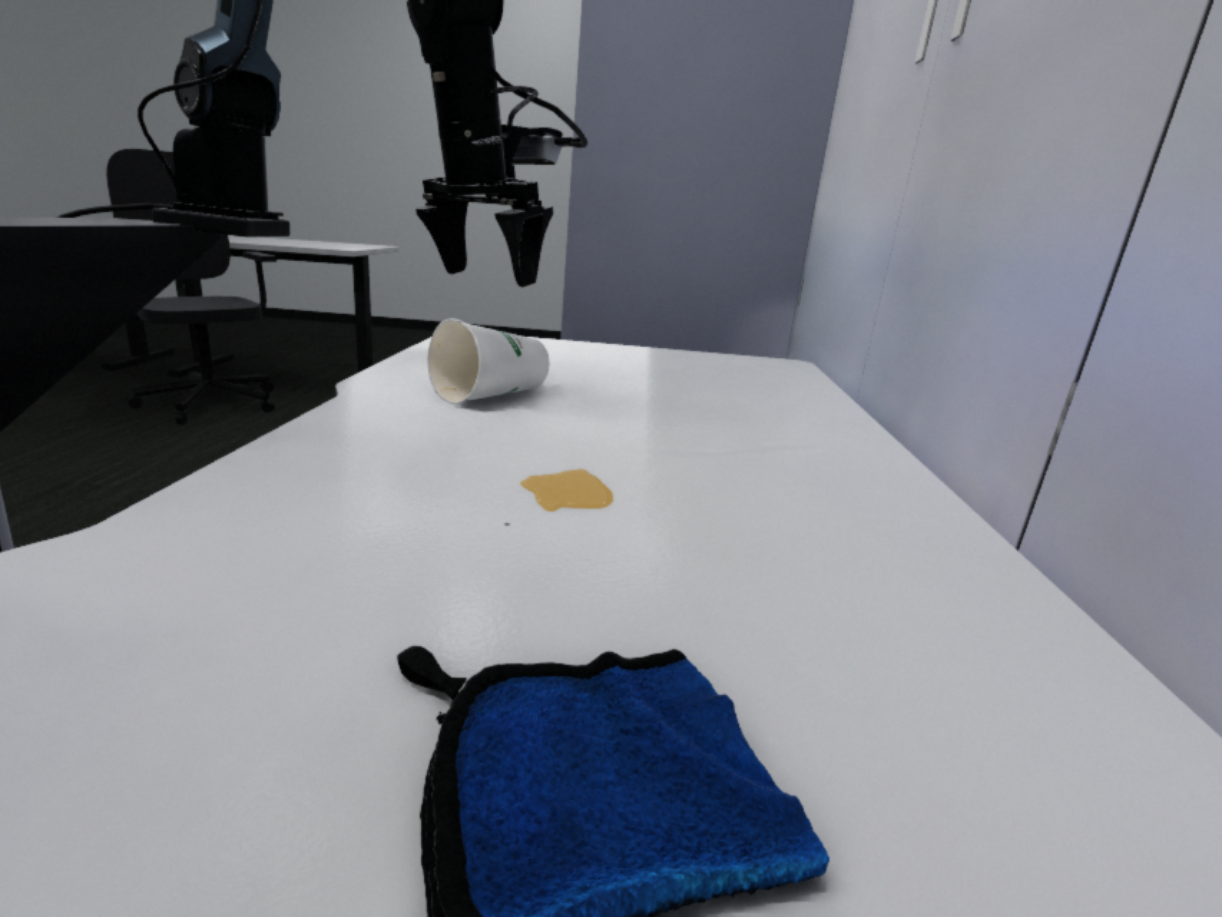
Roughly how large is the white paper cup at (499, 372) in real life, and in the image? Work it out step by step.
True size ≈ 13.2 cm
Opposite edges: (428, 355), (542, 383)
Size in pixels = √((542 - 428)² + (383 - 355)²) = 117 px
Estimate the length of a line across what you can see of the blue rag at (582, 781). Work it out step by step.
True size ≈ 11.6 cm
Opposite edges: (425, 781), (773, 781)
Size in pixels = 773 - 425 = 348 px
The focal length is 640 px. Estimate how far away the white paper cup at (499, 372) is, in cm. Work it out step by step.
Distance = focal length × true size / size in pixels = 640 × 13.2 / 117 = 72.2 cm
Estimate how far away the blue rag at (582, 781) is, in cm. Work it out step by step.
Distance = focal length × true size / size in pixels = 640 × 11.6 / 348 = 21.3 cm
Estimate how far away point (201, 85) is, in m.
0.678
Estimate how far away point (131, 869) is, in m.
0.192
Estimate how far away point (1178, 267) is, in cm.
34.3
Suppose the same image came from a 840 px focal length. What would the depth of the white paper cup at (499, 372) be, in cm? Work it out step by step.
Distance = focal length × true size / size in pixels = 840 × 13.2 / 117 = 94.8 cm
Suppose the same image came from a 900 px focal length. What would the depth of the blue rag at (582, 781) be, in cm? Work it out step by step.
Distance = focal length × true size / size in pixels = 900 × 11.6 / 348 = 30.0 cm
